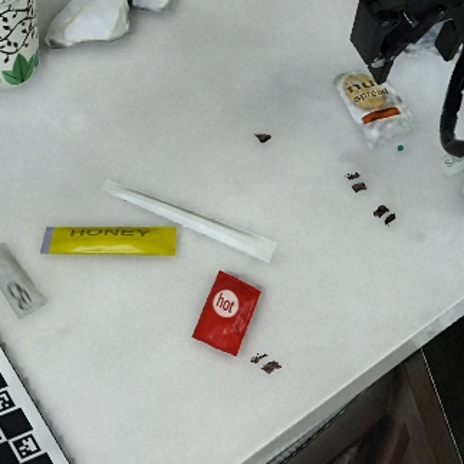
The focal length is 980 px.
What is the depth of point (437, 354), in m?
1.719
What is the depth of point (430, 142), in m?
0.885
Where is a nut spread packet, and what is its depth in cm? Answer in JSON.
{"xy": [385, 112], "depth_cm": 89.4}
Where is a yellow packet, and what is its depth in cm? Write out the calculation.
Pixel: (119, 236)
Opposite edges: (43, 240), (174, 240)
Size in pixels = 174 - 43 = 131 px
Physical size ≈ 10.7 cm
Depth = focal length · physical size / size in pixels = 980 · 10.7 / 131 = 80.0 cm
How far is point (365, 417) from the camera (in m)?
0.829
